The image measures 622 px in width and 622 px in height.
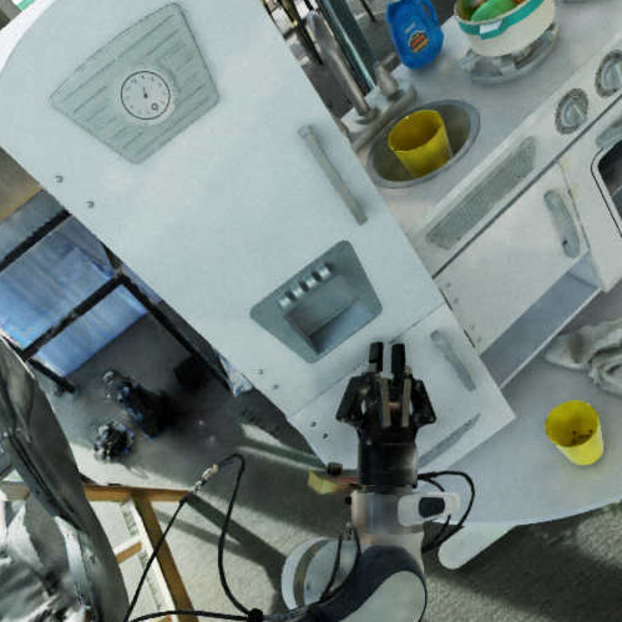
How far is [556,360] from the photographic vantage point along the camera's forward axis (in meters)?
1.20

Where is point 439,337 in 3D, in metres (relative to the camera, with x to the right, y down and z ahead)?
(0.165, 0.034, 0.932)

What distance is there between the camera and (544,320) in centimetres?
117.9

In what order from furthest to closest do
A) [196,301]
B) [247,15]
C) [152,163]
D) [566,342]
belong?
[566,342] > [196,301] > [152,163] > [247,15]

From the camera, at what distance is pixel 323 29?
3.274ft

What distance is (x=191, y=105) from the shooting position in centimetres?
67.8

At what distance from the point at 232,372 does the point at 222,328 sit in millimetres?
1886

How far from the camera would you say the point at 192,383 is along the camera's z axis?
2.81m

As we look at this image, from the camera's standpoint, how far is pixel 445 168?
93.2cm

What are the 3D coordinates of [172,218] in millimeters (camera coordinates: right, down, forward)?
(-134, -89, 734)

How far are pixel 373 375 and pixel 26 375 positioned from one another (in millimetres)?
1253

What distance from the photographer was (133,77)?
2.128 feet

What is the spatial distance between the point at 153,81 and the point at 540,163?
536 millimetres

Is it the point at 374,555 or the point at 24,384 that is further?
the point at 24,384

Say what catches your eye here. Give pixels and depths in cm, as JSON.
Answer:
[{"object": "white pot", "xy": [527, 23], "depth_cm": 93.1}, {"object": "white toy kitchen", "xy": [129, 46], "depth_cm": 63.5}]

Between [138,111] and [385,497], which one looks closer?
[138,111]

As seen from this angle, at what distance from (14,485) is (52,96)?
1810 mm

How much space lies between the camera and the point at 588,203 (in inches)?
41.13
